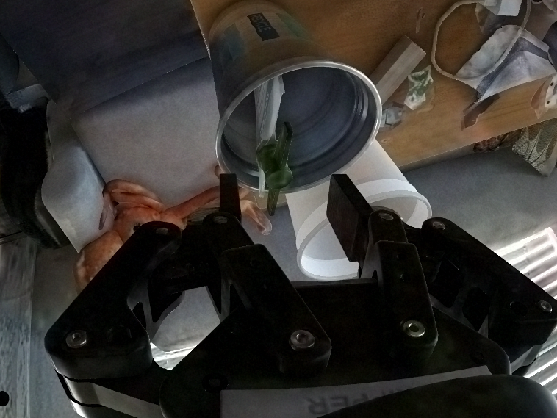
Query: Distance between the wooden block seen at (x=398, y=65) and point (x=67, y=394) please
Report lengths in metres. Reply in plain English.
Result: Close to 0.348 m.
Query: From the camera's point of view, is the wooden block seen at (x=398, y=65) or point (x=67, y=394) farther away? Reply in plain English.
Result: The wooden block seen at (x=398, y=65) is further.
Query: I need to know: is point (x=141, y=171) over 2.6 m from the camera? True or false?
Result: False.
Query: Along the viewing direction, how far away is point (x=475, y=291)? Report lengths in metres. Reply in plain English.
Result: Its depth is about 0.117 m.
